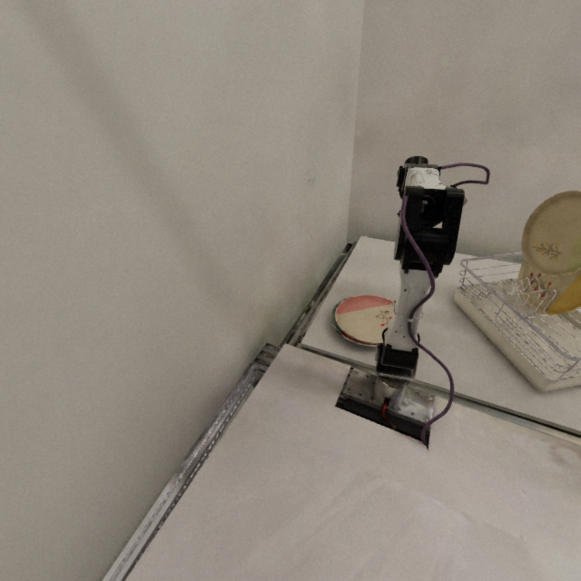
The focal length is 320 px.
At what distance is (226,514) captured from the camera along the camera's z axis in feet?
1.911

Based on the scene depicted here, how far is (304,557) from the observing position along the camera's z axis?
53.0 cm

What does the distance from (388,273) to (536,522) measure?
2.586 ft

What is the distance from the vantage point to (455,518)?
56.8cm

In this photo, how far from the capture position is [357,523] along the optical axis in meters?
0.567

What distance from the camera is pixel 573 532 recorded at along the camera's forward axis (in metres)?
0.549

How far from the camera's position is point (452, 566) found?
517mm

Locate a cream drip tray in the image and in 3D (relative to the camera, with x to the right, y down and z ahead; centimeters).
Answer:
(519, 364), at (58.6, 18.9, 81.9)

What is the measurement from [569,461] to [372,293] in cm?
62.9

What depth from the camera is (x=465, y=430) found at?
27.44 inches

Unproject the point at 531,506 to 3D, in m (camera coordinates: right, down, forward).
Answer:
(0.437, 0.391, 0.581)

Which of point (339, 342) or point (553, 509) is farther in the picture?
point (339, 342)

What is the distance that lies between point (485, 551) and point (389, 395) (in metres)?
0.289

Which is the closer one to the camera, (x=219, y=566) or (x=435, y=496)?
(x=219, y=566)

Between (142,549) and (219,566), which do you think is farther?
(142,549)

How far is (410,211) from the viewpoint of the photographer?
0.530 meters

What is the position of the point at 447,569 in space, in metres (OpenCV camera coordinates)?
(0.251, 0.448, 0.514)

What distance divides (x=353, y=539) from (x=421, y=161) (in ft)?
2.663
